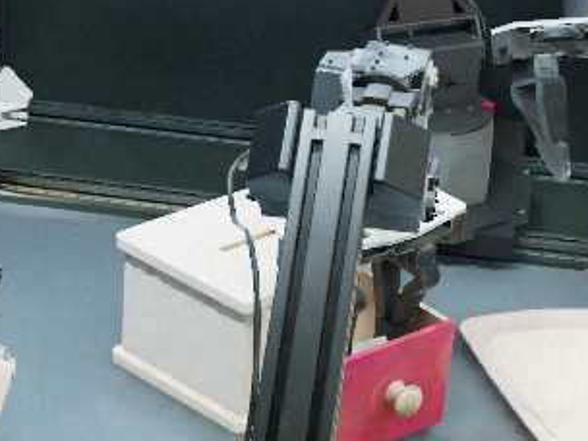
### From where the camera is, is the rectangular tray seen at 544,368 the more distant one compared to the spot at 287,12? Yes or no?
No.

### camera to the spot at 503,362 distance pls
About 5.7 ft.

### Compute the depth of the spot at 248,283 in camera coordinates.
About 5.2 ft.

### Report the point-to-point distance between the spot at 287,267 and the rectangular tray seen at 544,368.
About 2.1 ft.

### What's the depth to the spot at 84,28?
About 6.9 ft.

